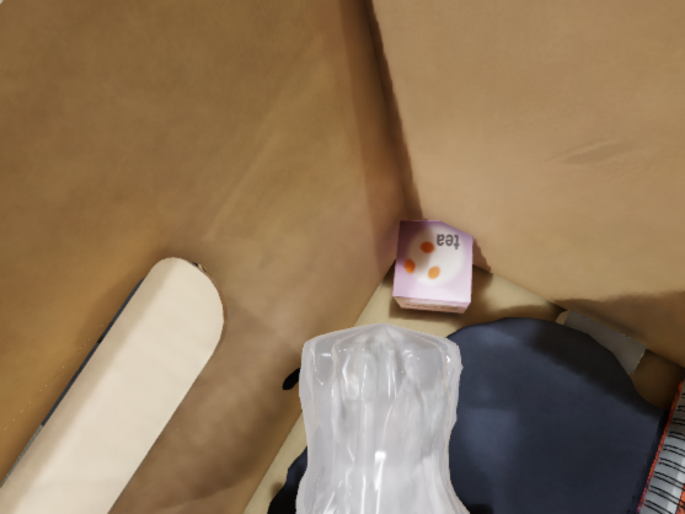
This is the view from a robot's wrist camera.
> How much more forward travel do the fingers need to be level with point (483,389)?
7.7 cm or so.
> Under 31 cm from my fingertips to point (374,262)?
yes
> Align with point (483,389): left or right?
Right!
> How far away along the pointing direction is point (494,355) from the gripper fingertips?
Something like 7.8 cm.
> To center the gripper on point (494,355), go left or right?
Right, I think.
